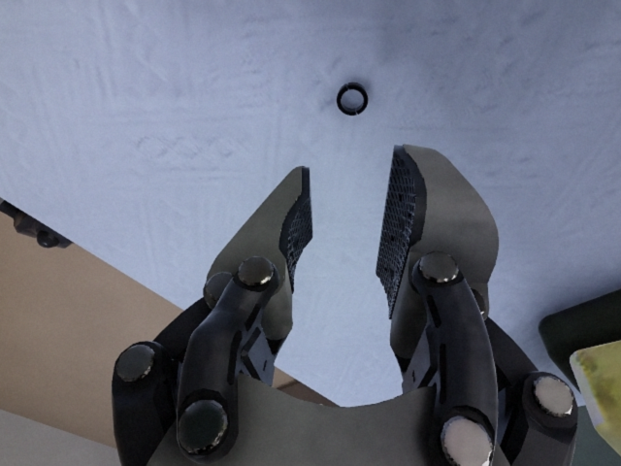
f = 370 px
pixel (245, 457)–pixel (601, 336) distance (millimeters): 224
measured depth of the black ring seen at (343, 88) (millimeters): 154
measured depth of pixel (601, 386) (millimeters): 179
